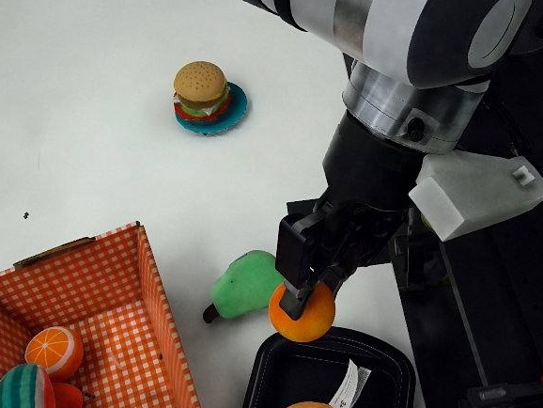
Q: Where along the depth axis is the toy hamburger at (210,86), counting from the camera?
A: 847 mm
Q: In this image, which is closer: the plush orange at (311,323) or the point at (448,235)?
A: The point at (448,235)
Q: What's the camera depth reading for the point at (349,222)?
A: 500 mm
Q: How far does the point at (22,400) lie from the point of view of this shot?
A: 554 mm
